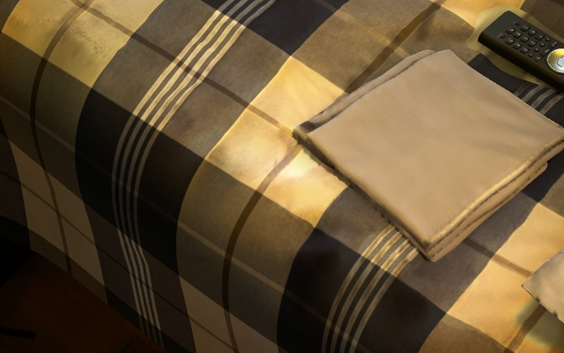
Q1. How far apart are the folded cloth near (x=392, y=146) and the black remote near (x=539, y=58) in real space, point to point?
A1. approx. 0.19 m

Q2. How far apart are the spot at pixel (x=185, y=78) and the spot at pixel (x=545, y=292) in real space, point to point?
A2. approx. 0.46 m

Q3. How far apart are the spot at pixel (x=7, y=300) and the spot at pixel (x=376, y=191) in real space, point to point?
A3. approx. 0.92 m

Q4. How far apart are the spot at pixel (x=267, y=165) and the spot at pixel (x=527, y=28) in real space, point to point?
A4. approx. 0.32 m

Q5. Does the spot at pixel (x=264, y=206) lie beyond 3 m of the camera? Yes or no?
A5. no

Q6. Tell me how far into the scene the black remote near (x=539, y=58) sits, measured from the camera.
A6. approx. 1.57 m

Q7. For this image, is the spot at pixel (x=267, y=165) less than 1 m away from the camera? Yes or no?
A7. no

Q8. Is it the case that the spot at pixel (x=527, y=28) lies farther from the camera than the spot at pixel (x=545, y=292)? Yes or no?
A8. yes

